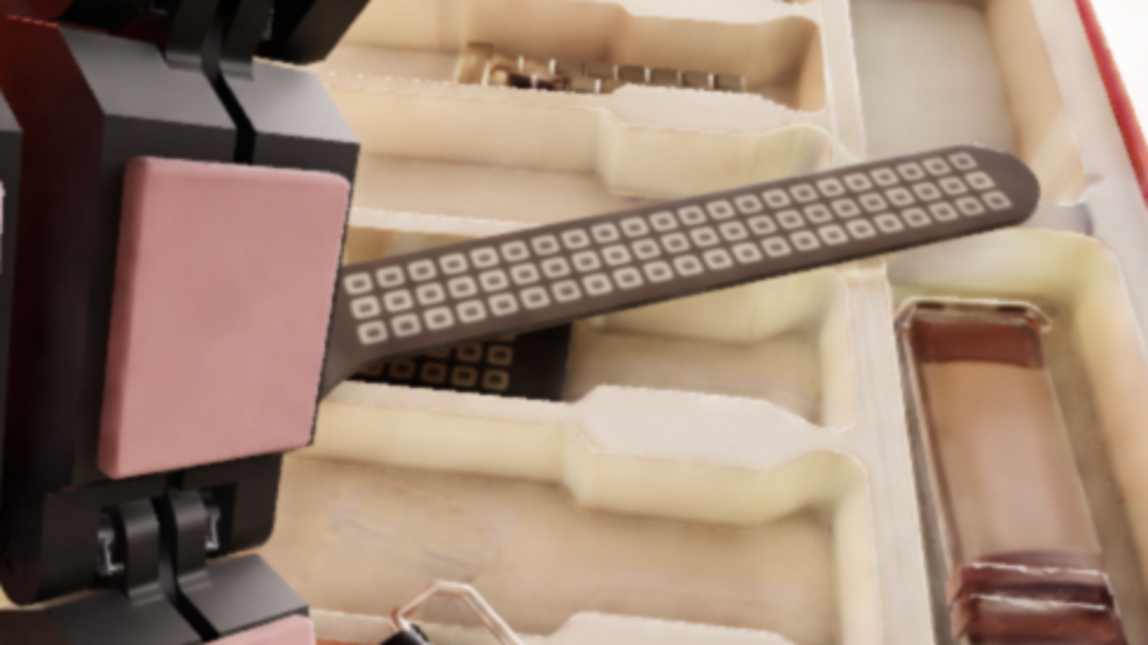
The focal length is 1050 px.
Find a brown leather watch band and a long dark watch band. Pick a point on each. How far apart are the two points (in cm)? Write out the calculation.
Brown leather watch band: at (1025, 494), depth ≈ 18.5 cm
Long dark watch band: at (768, 220), depth ≈ 20.7 cm
Gap across the image ≈ 6.5 cm
Depth gap = 20.7 − 18.5 = 2.2 cm
Straight-line distance = √(gap across the image² + depth gap²) = √(6.5² + 2.2²) = 6.9 cm
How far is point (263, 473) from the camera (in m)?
0.119
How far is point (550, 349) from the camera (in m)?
0.208
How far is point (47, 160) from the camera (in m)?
0.092
